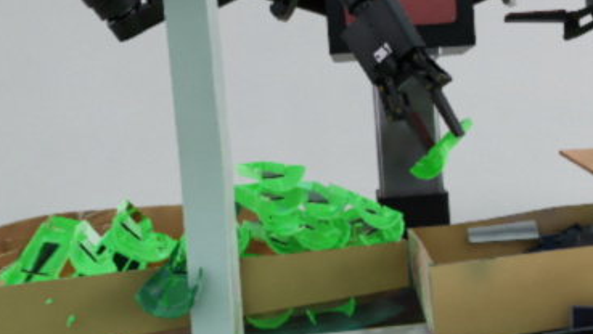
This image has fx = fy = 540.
Input: What is the distance between the green housing located at (x=439, y=161) and the point at (x=257, y=299), measured point to point?
Output: ~28.8 cm
Input: Tell me the distance between the point at (x=420, y=18) and the point at (x=460, y=235).
Output: ~58.4 cm
Input: Depth estimate for the point at (x=460, y=235), please.
Output: ~68.4 cm
Input: Between the point at (x=269, y=167) and the point at (x=420, y=18), which is at greater depth?
Output: The point at (x=420, y=18)
Input: Depth of the green housing located at (x=439, y=161) from the viewer?
Output: ~69.3 cm
